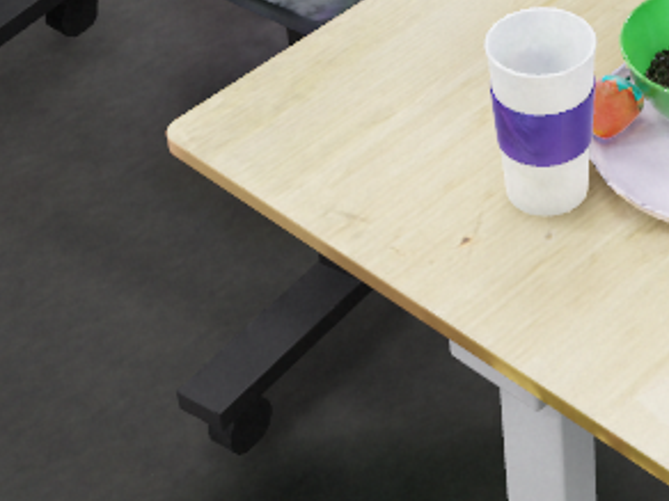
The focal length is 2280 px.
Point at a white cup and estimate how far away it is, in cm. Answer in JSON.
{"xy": [523, 104], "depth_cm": 180.2}
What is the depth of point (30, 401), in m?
2.841
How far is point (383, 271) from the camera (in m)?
1.844
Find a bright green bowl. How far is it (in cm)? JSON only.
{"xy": [658, 24], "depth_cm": 201.0}
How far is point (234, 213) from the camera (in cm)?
310.1
